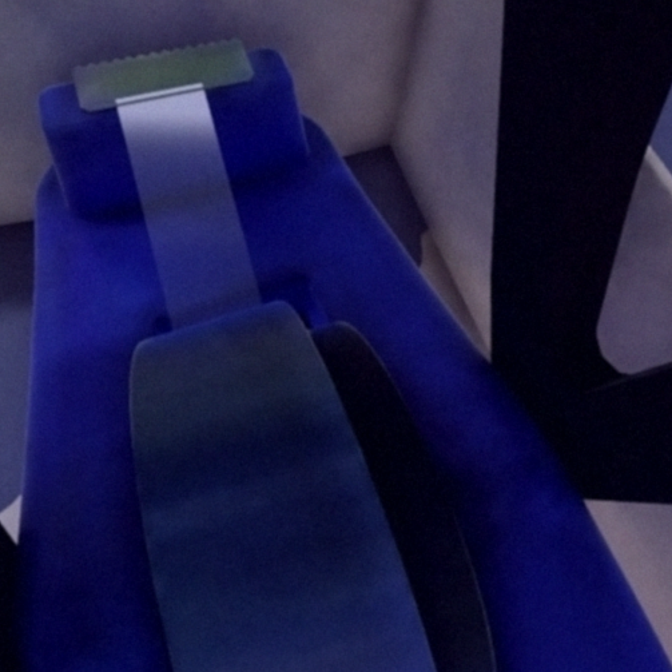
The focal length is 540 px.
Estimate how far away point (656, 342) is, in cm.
7.4
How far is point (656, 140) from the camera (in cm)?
15.6
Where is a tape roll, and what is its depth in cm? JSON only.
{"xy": [286, 648], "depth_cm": 2.8}
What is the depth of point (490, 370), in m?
0.060
